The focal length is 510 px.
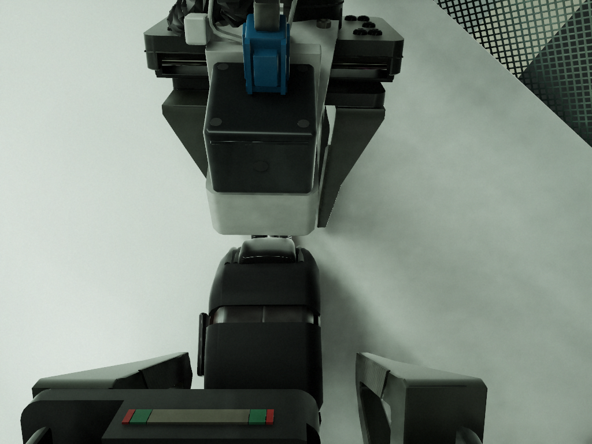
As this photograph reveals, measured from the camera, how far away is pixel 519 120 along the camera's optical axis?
0.989 feet

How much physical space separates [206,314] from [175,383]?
0.029m

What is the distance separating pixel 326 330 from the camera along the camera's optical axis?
26.2 cm

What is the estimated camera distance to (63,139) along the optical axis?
0.292 m

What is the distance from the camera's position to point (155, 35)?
0.193m

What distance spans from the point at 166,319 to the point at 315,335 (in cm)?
11.0

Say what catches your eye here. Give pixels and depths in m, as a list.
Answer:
- chair (557, 63): 0.332 m

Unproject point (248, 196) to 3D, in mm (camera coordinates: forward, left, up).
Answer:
(146, 14, 7)

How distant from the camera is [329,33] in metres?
0.187

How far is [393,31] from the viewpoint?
21.3cm

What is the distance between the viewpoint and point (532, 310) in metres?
0.267

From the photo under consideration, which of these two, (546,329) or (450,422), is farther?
(546,329)

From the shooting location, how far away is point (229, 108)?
0.131m

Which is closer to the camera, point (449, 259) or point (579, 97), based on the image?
point (449, 259)

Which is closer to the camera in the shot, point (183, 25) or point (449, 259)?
point (183, 25)

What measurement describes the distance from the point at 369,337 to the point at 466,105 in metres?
0.150

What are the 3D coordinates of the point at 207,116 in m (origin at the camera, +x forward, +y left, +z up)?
(0.129, 0.023, 0.027)

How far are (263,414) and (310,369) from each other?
6.5cm
